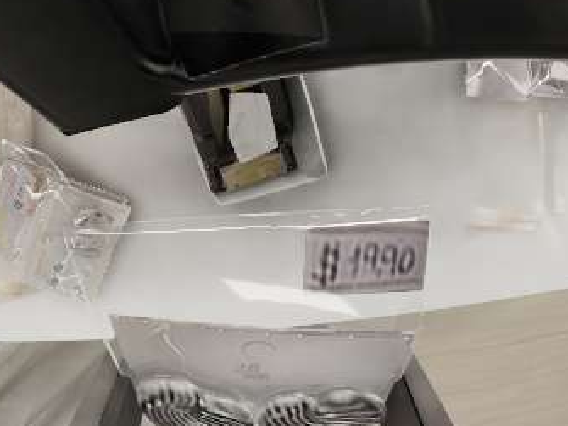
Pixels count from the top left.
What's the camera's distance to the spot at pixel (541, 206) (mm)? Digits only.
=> 208
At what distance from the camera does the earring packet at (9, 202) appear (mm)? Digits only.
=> 190
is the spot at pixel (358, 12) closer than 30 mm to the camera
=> no
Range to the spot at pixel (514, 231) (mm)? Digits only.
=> 212
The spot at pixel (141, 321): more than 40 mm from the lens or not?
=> yes
